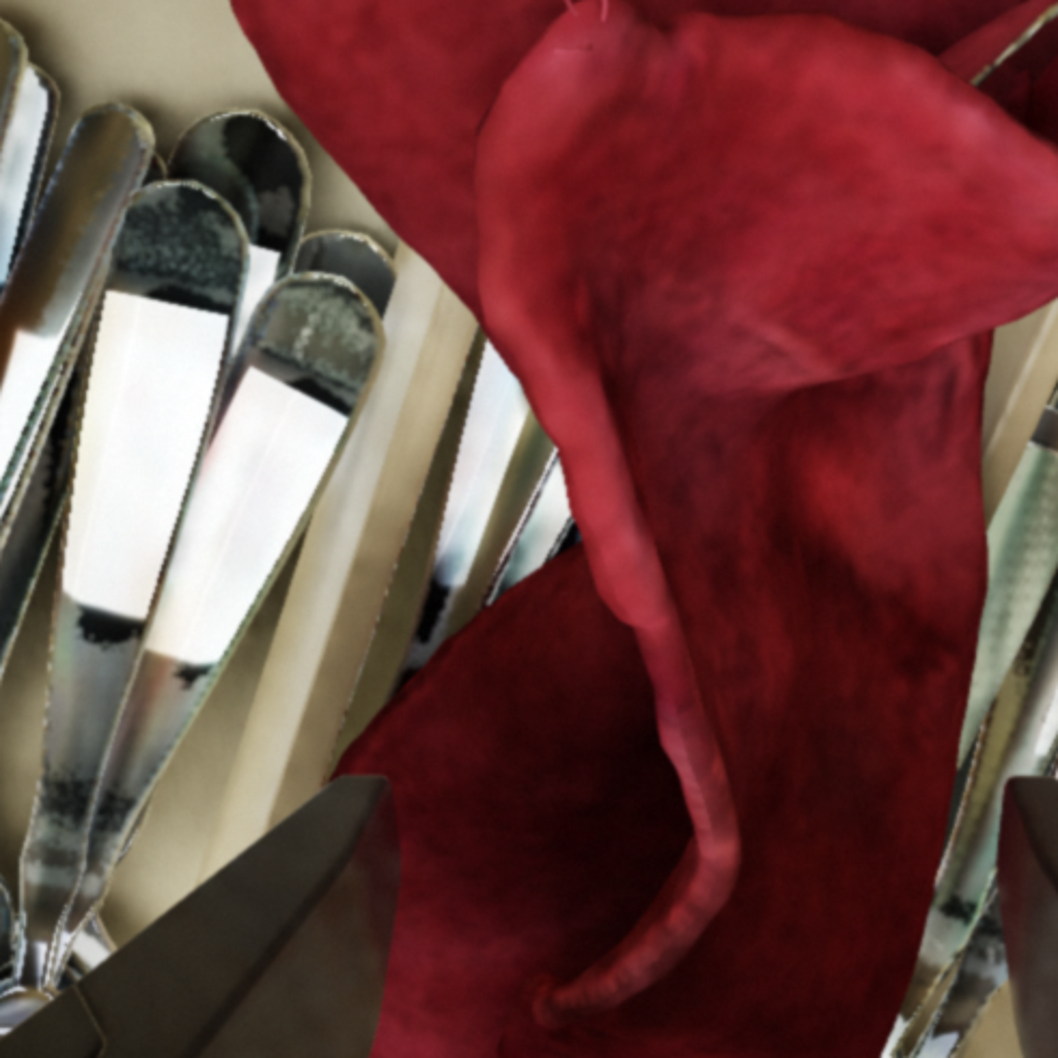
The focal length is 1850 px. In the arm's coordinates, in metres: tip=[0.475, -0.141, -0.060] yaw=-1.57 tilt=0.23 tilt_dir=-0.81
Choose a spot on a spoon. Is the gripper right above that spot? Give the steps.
Spoon: pixel (126, 449)
Where the gripper would land: (689, 772)
Offset right in the picture ~ -0.056 m
Offset up in the picture ~ -0.005 m, after correcting for the viewing angle (in raw pixels, the point is above the landing spot)
Picture right, in the arm's axes = (cos(yaw), sin(yaw)) = (cos(-1.57), sin(-1.57)) = (0.001, -1.000)
Picture up, in the arm's axes = (-sin(yaw), cos(yaw)) = (1.000, 0.001)
Move = offset right * picture right + offset up * picture up = -0.056 * (0.001, -1.000) + (-0.005) * (1.000, 0.001) = (-0.005, 0.056) m
Target = tip + move = (0.475, -0.141) + (-0.005, 0.056) = (0.470, -0.085) m
Length of the move = sqrt((-0.005)**2 + 0.056**2) = 0.056 m
Lined up (within 0.02 m)? 0.056 >= 0.02, so no
